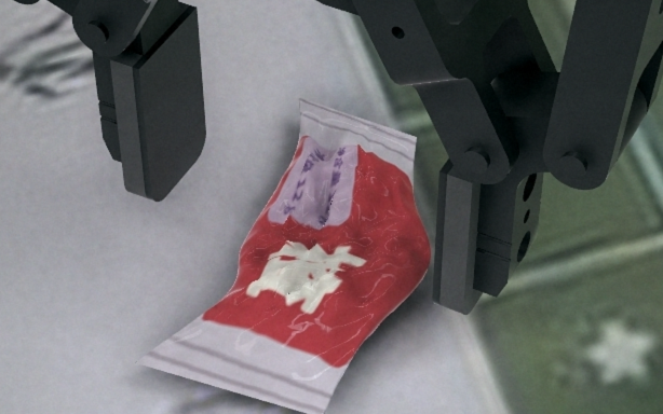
camera range to the red packaged snack seen at column 265, row 329:
0.396 m
point column 359, row 306 distance to camera:
0.398 m
distance camera to point column 183, row 364:
0.398 m
point column 423, row 288 camera range:
0.413 m
distance from point column 447, row 263 to the red packaged snack seen at column 265, row 329:
0.044 m
sensor-to-point column 601, row 260 distance:
0.413 m
